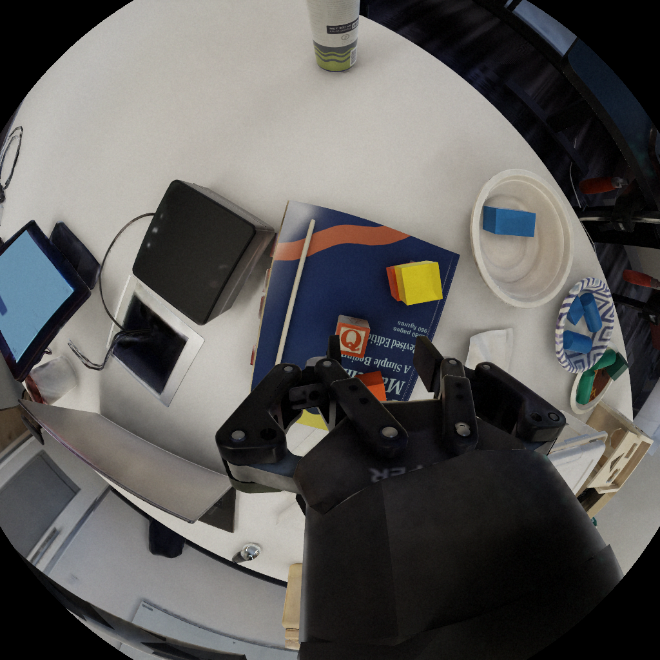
> Tell me whether the white bowl @ (497, 256) or the cube @ (349, 343) is closer to the end effector's fingertips. Answer in a sentence.
In the comparison of the white bowl @ (497, 256) and the cube @ (349, 343), the gripper's nearest is the cube.
> What's the left-right separation from the fingertips to the blue block @ (499, 215)? Use metres. A rough figure will do. Answer in a sentence.
Lining my fingers up with the blue block @ (499, 215) takes a sideways move of 0.15 meters right.
> I'm aiming for the blue cylinder @ (581, 343): left or right from here? Answer in a sentence.
From the hand's current position, the blue cylinder @ (581, 343) is to the right.
> Are my finger tips less than 0.27 meters off from the tablet @ (58, 290)? Return a boolean.
false
> From the wrist camera's point of view, how high or low is the blue cylinder @ (581, 343) relative to the gripper's aim? Use metres. A rough figure will do. Answer in a sentence.
For the arm to point straight at the blue cylinder @ (581, 343), its up/down shift in the gripper's own frame is 0.04 meters down.
> whats the distance to the silver laptop @ (87, 439) from the gripper fingers
Use metres. A rough figure will do. Tell me briefly.
The silver laptop @ (87, 439) sits 0.41 meters from the gripper's fingertips.
> Give the sideways, vertical and forward/back distances from the fingertips to the spray bottle @ (339, 48). Use metres. A rough figure will do. Answer in a sentence.
The gripper-frame move from the fingertips to the spray bottle @ (339, 48) is 0.02 meters left, 0.30 meters up and 0.11 meters forward.
